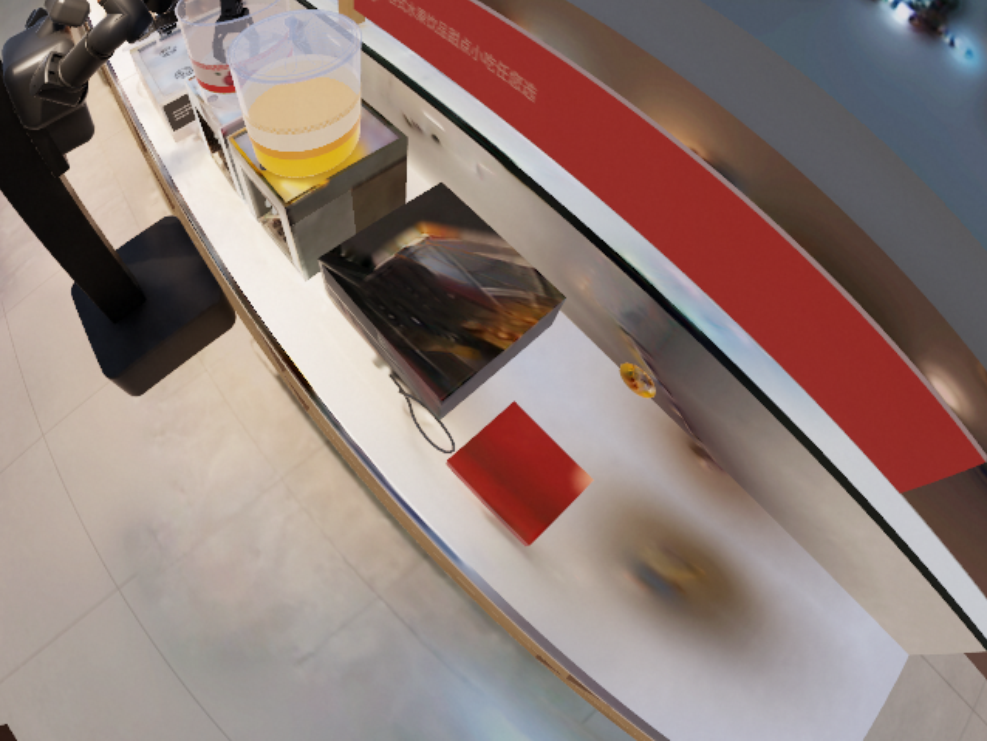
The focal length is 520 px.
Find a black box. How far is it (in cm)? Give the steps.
Position in the image: (438, 271)
Edge pixels: (380, 218), (505, 364)
Size in the image = √((505 - 380)² + (364 - 218)²) = 192 px
Real size ≈ 46.8 cm
Distance from the camera = focal length · real size / size in the image = 520 · 46.8 / 192 = 126.8 cm
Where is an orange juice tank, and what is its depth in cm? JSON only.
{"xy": [300, 136], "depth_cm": 101.4}
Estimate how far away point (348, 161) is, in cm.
118.2
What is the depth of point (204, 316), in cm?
181.6
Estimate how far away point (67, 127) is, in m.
1.033
